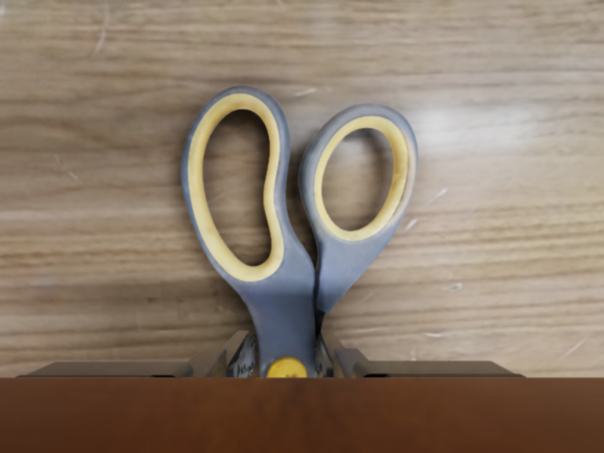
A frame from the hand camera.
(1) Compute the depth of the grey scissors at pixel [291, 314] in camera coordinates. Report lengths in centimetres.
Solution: About 10.7 cm.
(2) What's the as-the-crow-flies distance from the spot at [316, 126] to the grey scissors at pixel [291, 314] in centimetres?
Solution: About 7.6 cm apart.
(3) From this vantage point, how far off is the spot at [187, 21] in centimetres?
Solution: It's about 11.0 cm away.
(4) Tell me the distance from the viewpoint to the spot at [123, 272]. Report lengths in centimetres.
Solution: Roughly 12.5 cm.
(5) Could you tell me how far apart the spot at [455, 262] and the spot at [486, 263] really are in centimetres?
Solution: Straight line: 1.4 cm.
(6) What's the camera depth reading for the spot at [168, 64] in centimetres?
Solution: Roughly 11.3 cm.
